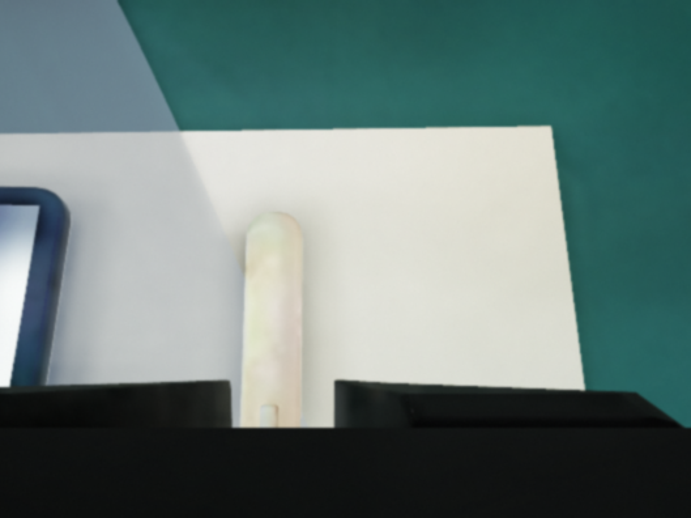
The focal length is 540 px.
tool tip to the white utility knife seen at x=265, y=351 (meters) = 0.042
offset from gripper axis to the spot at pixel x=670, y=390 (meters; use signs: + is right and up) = 0.114, -0.016
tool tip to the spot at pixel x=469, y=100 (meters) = 0.130
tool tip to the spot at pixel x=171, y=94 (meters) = 0.127
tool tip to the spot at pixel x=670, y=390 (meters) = 0.125
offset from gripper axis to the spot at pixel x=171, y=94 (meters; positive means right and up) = -0.045, 0.075
